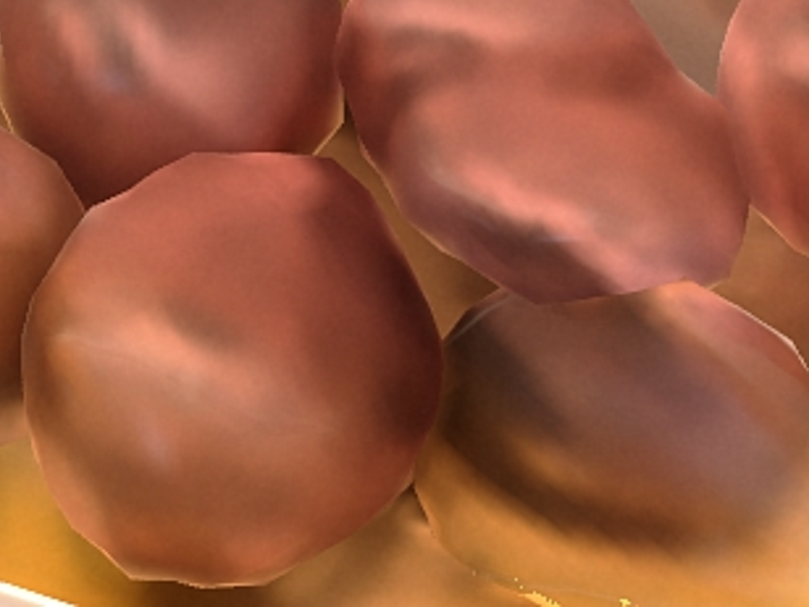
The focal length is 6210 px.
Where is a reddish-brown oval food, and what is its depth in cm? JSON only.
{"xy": [481, 122], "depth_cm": 67.2}
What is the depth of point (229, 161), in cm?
67.7
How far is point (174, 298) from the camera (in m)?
0.660
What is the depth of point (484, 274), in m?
0.671
